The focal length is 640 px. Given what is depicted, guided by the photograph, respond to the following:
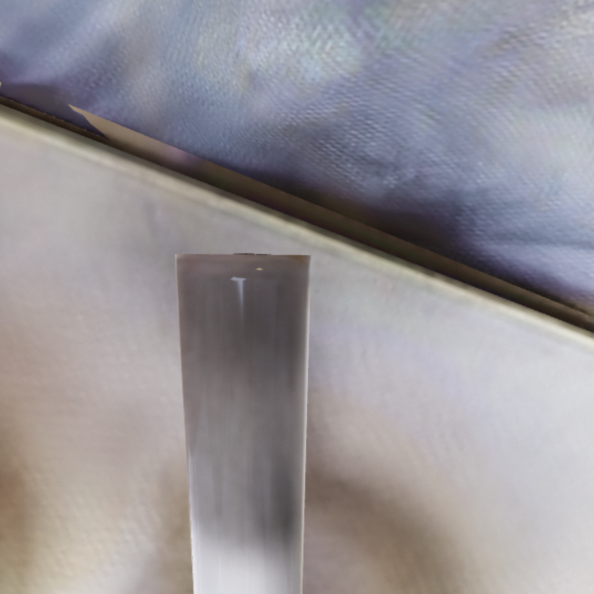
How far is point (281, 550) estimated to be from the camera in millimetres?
184

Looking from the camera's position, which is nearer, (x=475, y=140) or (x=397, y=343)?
(x=397, y=343)

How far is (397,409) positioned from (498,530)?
0.086m

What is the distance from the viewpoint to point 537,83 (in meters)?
0.347

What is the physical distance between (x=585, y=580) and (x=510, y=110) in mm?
253

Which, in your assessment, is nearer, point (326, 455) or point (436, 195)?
point (326, 455)

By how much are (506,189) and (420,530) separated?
18.6 cm

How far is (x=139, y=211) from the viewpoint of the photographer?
317mm

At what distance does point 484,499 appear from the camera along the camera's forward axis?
33.4 cm

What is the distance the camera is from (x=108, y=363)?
1.054 ft

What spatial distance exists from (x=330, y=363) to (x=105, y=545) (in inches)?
6.06

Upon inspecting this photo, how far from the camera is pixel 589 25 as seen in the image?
1.101ft

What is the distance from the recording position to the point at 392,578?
1.100 ft

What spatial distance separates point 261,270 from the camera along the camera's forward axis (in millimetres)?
156

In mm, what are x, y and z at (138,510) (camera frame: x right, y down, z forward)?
(-83, 113, 327)

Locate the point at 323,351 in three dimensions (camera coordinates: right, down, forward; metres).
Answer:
(0.013, 0.028, 0.325)

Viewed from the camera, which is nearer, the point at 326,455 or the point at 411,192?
the point at 326,455
